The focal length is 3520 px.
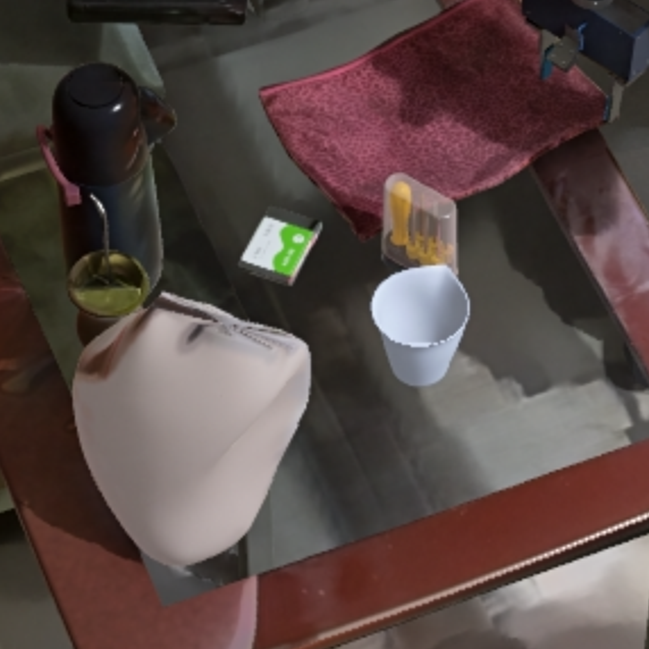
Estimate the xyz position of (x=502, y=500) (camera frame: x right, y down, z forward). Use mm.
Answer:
(201, 199, 3997)

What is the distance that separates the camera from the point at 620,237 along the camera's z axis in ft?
13.84

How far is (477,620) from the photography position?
4.82 meters

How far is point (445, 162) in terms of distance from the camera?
4.28m

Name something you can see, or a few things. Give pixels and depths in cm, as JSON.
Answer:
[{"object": "white plastic bag", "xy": [191, 445], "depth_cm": 382.9}, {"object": "plastic cup", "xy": [434, 321], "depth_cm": 409.9}]

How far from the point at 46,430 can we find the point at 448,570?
49.8cm

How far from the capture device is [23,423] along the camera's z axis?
160.19 inches

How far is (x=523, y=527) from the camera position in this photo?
13.041 feet

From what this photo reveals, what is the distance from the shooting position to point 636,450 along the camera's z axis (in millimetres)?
4035

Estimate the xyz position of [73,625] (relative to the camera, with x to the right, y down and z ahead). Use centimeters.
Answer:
(-27.8, 33.3, 390.7)

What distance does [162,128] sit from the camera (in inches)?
156.65

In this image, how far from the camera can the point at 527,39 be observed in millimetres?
4389
